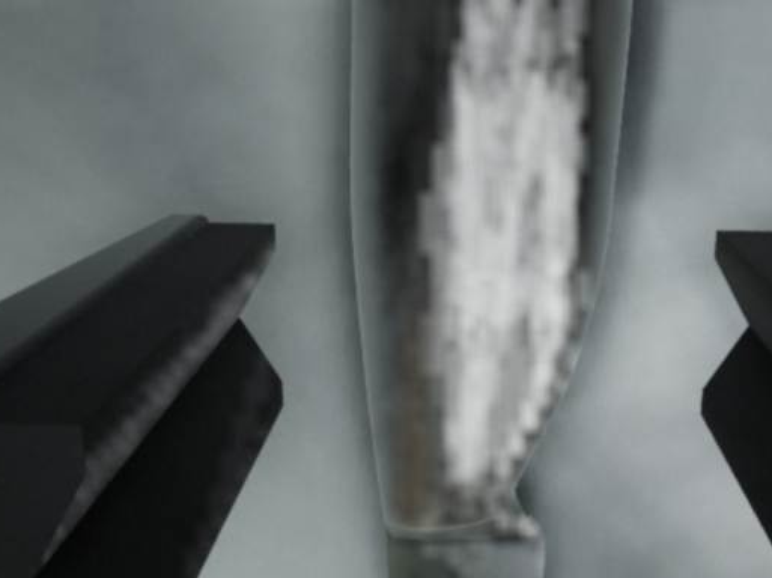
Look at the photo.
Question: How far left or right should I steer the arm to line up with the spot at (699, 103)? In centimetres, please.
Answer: right: 2.6 cm

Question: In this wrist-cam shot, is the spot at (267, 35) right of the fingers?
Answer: no

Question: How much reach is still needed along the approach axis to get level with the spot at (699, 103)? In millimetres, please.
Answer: 16 mm

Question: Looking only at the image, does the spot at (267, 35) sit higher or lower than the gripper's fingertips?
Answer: higher

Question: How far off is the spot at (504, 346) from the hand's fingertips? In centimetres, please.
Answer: 0.9 cm

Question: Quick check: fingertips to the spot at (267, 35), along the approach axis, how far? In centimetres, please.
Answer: 1.2 cm

